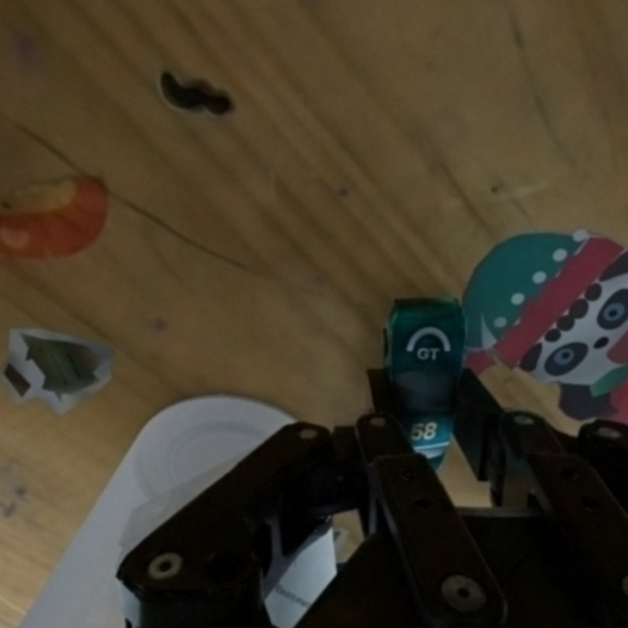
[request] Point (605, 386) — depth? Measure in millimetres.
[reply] 186 mm
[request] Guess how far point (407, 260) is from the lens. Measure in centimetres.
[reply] 16.2 cm
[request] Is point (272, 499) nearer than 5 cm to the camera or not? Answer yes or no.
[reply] no
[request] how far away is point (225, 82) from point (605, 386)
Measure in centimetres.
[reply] 17.9 cm
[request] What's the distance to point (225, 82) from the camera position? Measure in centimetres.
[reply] 13.7 cm
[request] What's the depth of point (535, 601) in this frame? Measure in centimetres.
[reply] 7.1 cm
